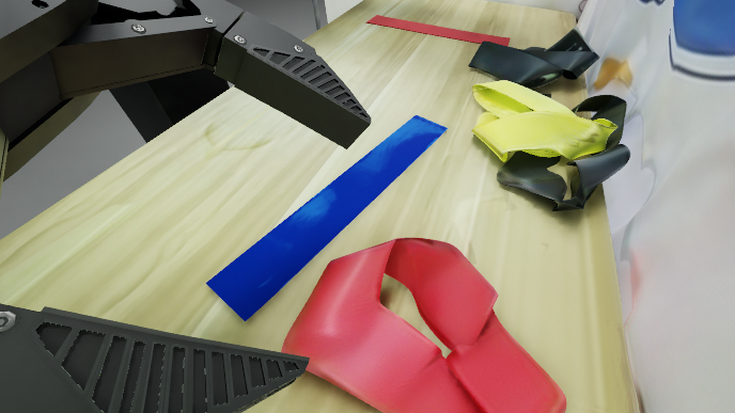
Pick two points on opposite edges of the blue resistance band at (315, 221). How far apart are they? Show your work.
Physical size ≈ 28.5 cm
Edges: (225, 302), (430, 120)
Apparent size = √((430 − 225)² + (302 − 120)²) = 274 px
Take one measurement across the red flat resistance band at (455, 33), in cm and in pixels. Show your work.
Physical size ≈ 29.2 cm
Edges: (369, 19), (508, 43)
Apparent size = √((508 − 369)² + (43 − 19)²) = 141 px
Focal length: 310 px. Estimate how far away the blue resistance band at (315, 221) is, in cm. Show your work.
Depth = focal length × physical size ÷ apparent size = 310 × 28.5 ÷ 274 = 32.2 cm
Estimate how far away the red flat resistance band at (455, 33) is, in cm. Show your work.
Depth = focal length × physical size ÷ apparent size = 310 × 29.2 ÷ 141 = 64.2 cm
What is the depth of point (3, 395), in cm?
6.2
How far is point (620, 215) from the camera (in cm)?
31.5
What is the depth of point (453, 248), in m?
0.224
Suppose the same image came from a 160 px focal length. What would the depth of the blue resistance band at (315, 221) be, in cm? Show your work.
Depth = focal length × physical size ÷ apparent size = 160 × 28.5 ÷ 274 = 16.6 cm
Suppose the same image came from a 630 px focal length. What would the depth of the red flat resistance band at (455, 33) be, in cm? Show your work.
Depth = focal length × physical size ÷ apparent size = 630 × 29.2 ÷ 141 = 130.5 cm
